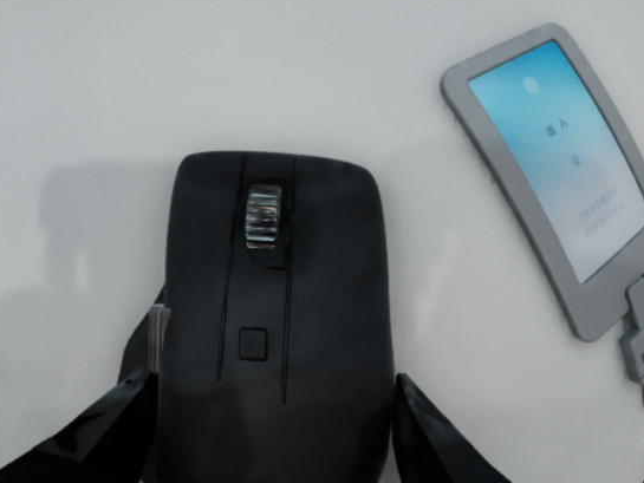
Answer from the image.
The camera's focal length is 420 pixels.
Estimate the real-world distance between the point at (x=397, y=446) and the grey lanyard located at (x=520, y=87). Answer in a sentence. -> Measured in 3D, the distance from the point at (x=397, y=446) to the grey lanyard located at (x=520, y=87) is 12.7 cm.
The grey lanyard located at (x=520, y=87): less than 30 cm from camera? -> yes
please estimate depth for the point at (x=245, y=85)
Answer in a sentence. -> Along the camera's viewing axis, the point at (x=245, y=85) is 13.5 cm out.
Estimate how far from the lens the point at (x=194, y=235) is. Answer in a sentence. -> The point at (x=194, y=235) sits 9.5 cm from the camera.
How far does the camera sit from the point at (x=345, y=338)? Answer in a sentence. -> The distance between the lens and the point at (x=345, y=338) is 9.4 cm.
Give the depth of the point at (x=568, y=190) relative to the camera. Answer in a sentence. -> From where the picture was taken, the point at (x=568, y=190) is about 13.6 cm away.
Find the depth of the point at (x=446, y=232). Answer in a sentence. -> Looking through the camera, the point at (x=446, y=232) is about 13.5 cm away.
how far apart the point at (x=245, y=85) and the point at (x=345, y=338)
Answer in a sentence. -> The distance separating the point at (x=245, y=85) and the point at (x=345, y=338) is roughly 9.0 cm.
